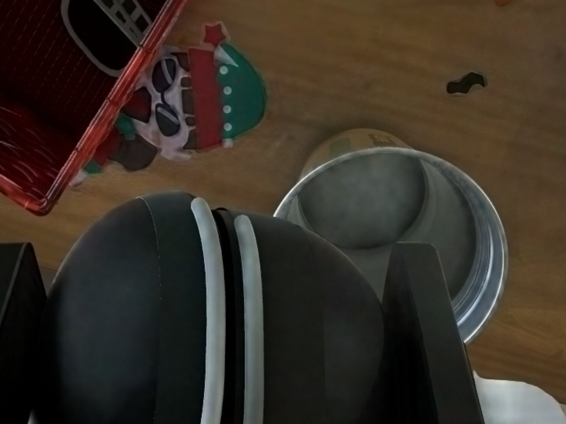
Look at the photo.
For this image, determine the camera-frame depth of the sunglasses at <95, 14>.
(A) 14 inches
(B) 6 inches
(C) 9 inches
(A) 14 inches
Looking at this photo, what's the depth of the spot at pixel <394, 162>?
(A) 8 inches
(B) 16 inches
(B) 16 inches
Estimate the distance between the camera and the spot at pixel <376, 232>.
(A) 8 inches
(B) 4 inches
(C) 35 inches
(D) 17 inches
(D) 17 inches
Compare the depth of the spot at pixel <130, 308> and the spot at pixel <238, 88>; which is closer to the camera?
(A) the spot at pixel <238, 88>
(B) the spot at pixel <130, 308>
(B) the spot at pixel <130, 308>
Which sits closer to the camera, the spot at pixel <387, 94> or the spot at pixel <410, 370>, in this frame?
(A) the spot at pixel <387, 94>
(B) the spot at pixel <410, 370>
(B) the spot at pixel <410, 370>
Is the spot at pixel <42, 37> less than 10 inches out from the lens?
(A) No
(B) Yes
(A) No
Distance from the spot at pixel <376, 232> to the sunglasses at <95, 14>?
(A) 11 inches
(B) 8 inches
(B) 8 inches
